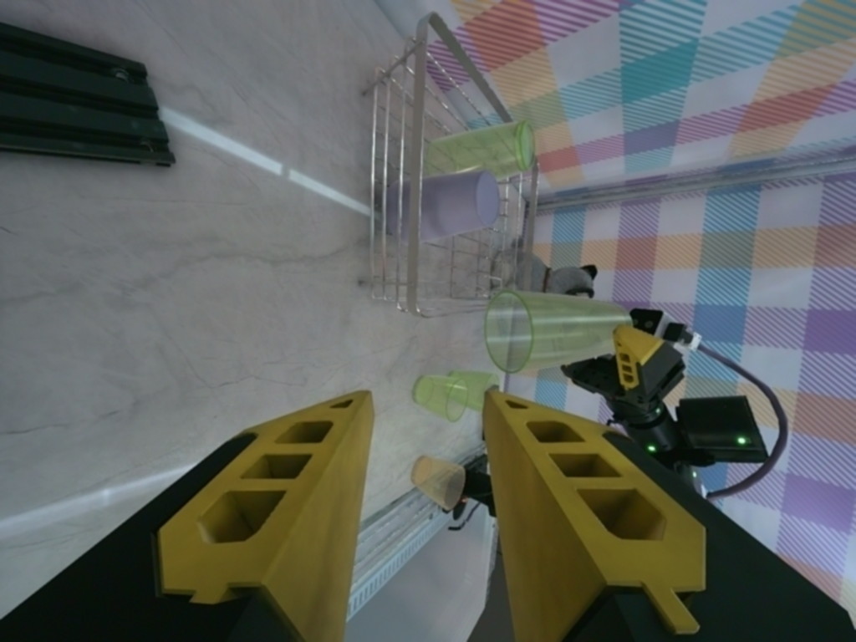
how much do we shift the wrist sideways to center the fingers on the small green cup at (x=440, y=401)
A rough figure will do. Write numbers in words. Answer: right one inch
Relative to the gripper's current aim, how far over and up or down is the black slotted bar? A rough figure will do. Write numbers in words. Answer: left eight inches / up four inches
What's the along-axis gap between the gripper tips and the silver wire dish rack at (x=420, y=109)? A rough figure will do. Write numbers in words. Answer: eleven inches
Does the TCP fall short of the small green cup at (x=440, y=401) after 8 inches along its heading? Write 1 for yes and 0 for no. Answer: 1
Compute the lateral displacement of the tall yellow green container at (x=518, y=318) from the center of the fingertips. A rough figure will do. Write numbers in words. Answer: right four inches
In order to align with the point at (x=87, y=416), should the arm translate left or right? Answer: left
